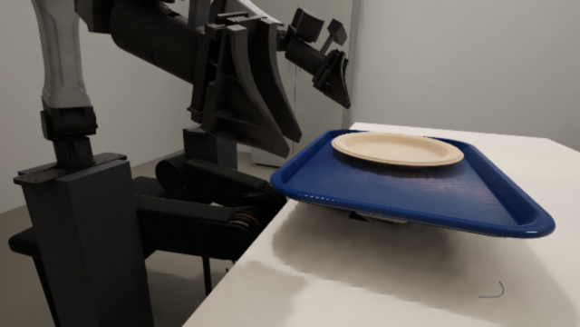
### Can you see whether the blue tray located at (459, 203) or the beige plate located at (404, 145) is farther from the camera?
The beige plate.

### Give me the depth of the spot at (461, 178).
42.5 cm.

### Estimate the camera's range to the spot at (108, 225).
62.4 cm.

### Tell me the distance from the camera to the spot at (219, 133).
27.4 cm.

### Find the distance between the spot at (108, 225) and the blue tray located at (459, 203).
67.2 cm.

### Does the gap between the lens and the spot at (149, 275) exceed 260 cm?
No.

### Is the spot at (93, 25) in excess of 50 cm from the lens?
No.

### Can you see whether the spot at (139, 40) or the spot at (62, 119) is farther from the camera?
The spot at (62, 119).

